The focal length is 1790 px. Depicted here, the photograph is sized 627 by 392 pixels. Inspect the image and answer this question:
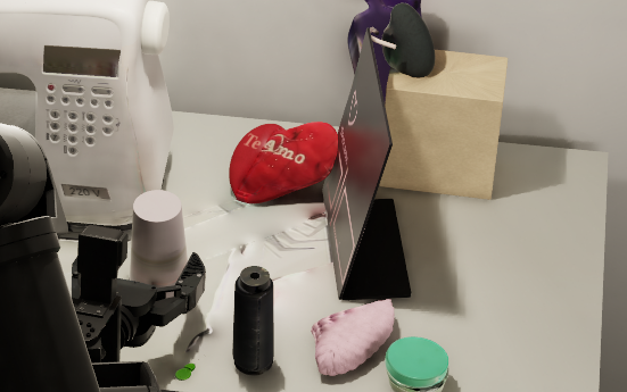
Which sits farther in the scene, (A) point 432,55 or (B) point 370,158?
(A) point 432,55

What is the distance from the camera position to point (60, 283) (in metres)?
1.444

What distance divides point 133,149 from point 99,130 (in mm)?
45

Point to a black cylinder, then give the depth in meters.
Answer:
[255, 347], 1.933 meters

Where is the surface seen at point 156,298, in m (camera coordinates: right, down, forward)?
(-0.170, 0.111, 1.930)

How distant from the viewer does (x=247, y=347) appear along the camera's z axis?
6.345 ft

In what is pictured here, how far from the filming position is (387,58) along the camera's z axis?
6.989 ft

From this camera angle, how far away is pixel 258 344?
1.932m

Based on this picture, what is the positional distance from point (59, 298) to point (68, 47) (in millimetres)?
601

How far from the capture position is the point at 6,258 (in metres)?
1.414

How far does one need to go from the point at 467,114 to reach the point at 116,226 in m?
0.436

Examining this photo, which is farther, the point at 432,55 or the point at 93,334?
the point at 432,55

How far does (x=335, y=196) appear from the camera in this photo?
212.8 cm

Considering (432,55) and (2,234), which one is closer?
(2,234)

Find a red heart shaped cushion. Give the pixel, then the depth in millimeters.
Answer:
(287,168), 2156 millimeters

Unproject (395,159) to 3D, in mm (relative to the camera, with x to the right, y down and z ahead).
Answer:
(100, -44, 2175)

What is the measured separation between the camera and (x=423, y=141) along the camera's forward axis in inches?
84.64

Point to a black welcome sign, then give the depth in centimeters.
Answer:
[361,251], 211.1 centimeters

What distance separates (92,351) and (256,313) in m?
0.203

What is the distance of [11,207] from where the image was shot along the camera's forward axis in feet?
4.745
